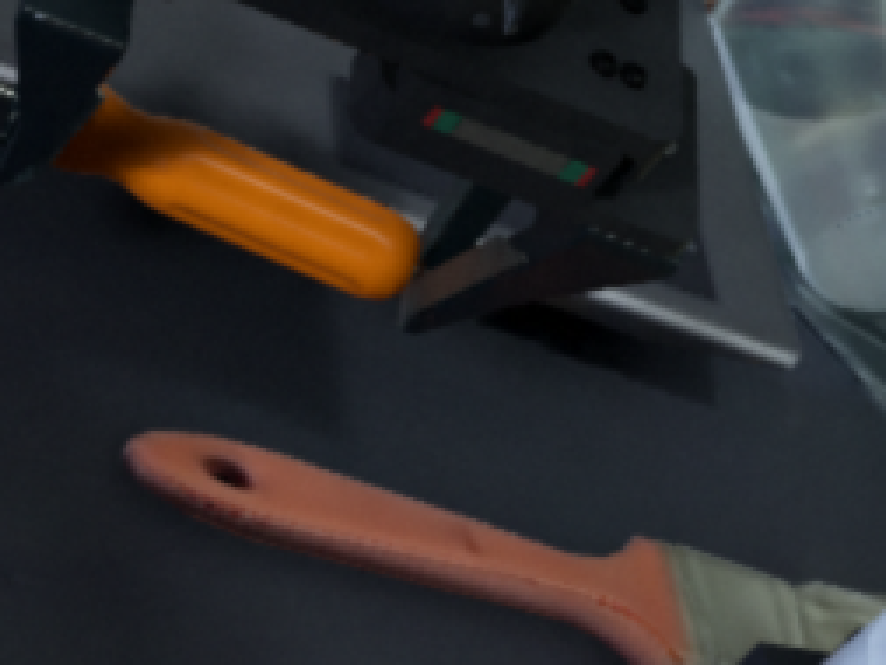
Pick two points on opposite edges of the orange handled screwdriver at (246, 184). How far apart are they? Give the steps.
Actual size ≈ 1.9 cm
Opposite edges: (223, 237), (261, 150)
Size in the image = sqrt((261 - 223)^2 + (237 - 150)^2) = 95 px
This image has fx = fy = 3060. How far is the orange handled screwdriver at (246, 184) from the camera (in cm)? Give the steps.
Distance from the camera = focal length * actual size / size in the image = 3060 * 1.9 / 95 = 61.2 cm
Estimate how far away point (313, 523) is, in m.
0.61
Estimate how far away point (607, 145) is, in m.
0.55
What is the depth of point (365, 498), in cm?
62.7
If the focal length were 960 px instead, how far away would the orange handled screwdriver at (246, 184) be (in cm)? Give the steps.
Distance from the camera = focal length * actual size / size in the image = 960 * 1.9 / 95 = 19.2 cm
